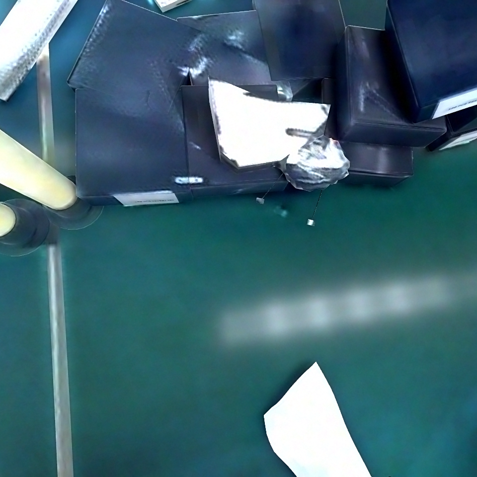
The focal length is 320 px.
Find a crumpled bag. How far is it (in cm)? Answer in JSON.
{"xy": [302, 172], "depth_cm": 28.8}
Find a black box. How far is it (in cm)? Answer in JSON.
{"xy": [134, 158], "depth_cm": 28.4}
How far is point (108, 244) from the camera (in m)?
0.30
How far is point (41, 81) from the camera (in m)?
0.32
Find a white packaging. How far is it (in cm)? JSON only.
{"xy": [291, 428], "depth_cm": 28.5}
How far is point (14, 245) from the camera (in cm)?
28.7
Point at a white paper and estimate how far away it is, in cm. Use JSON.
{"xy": [241, 117], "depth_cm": 27.4}
